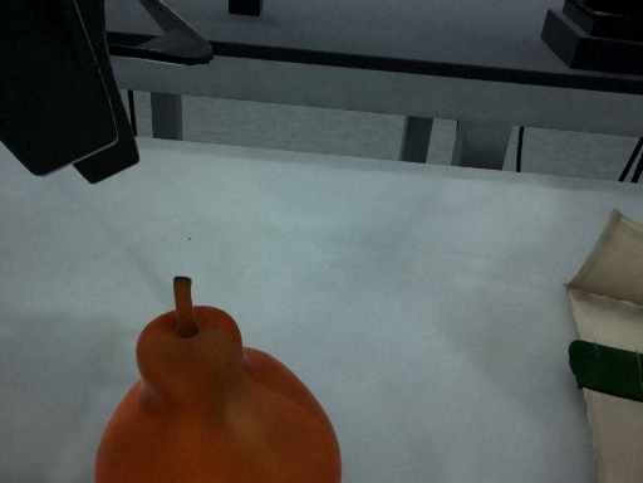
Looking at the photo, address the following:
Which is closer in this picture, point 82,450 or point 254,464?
point 254,464

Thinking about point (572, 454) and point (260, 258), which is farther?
point (260, 258)

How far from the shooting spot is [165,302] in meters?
0.348

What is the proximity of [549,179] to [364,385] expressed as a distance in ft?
1.017

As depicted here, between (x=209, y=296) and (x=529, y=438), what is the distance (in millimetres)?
179

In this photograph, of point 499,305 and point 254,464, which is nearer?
point 254,464

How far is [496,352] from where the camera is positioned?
1.097 ft

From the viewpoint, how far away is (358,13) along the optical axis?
669mm

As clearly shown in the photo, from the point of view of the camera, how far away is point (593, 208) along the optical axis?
19.47 inches

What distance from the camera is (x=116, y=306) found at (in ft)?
1.122

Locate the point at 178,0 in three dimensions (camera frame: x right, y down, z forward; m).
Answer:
(-0.144, -0.243, 0.649)

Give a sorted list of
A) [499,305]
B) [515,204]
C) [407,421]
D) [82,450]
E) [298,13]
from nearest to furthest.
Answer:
[82,450] → [407,421] → [499,305] → [515,204] → [298,13]

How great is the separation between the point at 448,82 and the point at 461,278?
21.7 centimetres

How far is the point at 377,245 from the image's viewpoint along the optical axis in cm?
41.9

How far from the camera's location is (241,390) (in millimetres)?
198

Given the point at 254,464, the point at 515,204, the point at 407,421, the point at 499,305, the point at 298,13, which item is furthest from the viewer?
the point at 298,13

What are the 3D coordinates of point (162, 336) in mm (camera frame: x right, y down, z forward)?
(-47, 28, 192)

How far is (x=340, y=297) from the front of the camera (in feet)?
1.200

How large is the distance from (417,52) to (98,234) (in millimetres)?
306

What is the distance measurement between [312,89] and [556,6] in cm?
42.7

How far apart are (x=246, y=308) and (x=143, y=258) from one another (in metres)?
0.078

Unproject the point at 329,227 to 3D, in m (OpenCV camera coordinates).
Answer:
(0.006, -0.010, 0.435)

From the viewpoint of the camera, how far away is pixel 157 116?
3.318 ft
